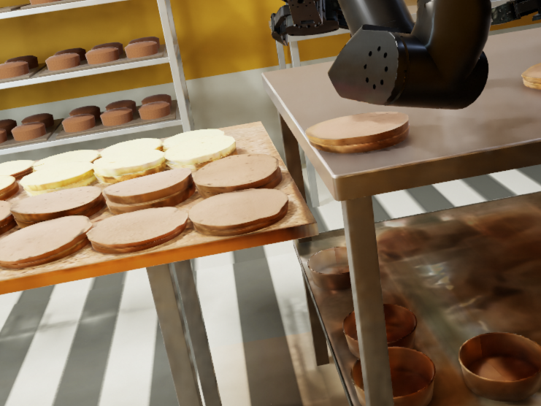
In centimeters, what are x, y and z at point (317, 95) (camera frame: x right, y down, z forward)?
(10.2, -23.1, 142.7)

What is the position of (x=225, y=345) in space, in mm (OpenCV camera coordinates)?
(-151, 477, 2252)

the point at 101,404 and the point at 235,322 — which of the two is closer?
the point at 101,404

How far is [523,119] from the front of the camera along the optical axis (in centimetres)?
103.9

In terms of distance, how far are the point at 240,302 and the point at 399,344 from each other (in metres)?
1.258

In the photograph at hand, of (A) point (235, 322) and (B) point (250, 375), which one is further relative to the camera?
(A) point (235, 322)

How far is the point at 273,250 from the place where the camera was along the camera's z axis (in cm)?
289.7

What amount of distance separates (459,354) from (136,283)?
1811 mm

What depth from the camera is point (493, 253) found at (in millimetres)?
1678

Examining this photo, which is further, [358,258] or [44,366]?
[44,366]

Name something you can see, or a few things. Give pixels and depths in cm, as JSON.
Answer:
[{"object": "light brown cake", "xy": [233, 221], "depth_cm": 102.4}, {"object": "cake tin", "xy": [509, 374], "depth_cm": 122.1}]

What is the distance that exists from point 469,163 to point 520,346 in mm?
496

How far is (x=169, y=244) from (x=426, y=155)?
0.406 m

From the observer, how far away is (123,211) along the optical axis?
1174mm

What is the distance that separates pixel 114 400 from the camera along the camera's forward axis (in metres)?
2.064

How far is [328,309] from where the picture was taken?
1.550 m

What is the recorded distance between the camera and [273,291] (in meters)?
2.553

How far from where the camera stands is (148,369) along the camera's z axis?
2194 millimetres
